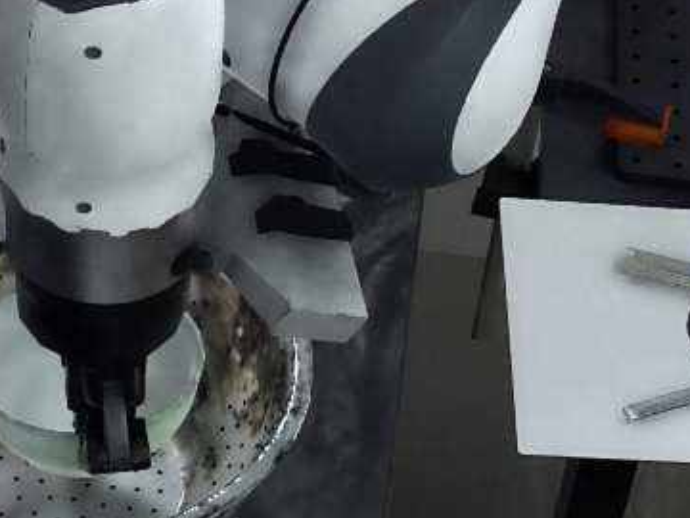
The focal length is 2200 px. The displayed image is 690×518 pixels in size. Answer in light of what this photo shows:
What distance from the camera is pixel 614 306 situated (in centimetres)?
126.8

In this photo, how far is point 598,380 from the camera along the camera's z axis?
122.6 cm

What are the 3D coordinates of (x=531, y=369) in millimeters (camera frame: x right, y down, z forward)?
(105, 62, 1228)

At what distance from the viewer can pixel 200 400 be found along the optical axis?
1.19 m

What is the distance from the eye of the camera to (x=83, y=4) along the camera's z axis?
77.8cm

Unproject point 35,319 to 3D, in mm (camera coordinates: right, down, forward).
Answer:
(-131, 26, 943)

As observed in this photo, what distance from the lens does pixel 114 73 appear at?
79.4 cm

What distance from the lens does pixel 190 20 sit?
0.80 meters

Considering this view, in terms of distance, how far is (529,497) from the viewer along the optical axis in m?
2.57

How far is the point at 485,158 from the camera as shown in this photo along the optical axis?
2.823ft

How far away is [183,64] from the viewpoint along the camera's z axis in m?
0.81
